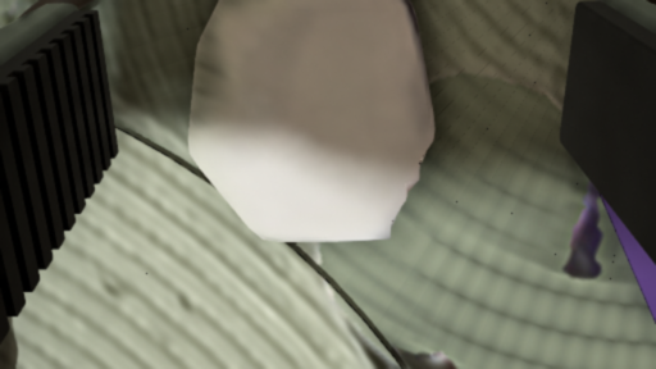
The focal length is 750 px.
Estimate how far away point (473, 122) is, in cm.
14.8
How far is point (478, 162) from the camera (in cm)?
14.9
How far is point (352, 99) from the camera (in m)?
0.140
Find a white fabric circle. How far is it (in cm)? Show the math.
Pixel: (270, 95)
Edges: (189, 121), (434, 121)
Span in pixels = 434 − 189 = 245 px
Actual span ≈ 4.7 cm
Depth = focal length × actual span ÷ span in pixels = 750 × 4.7 ÷ 245 = 14.4 cm
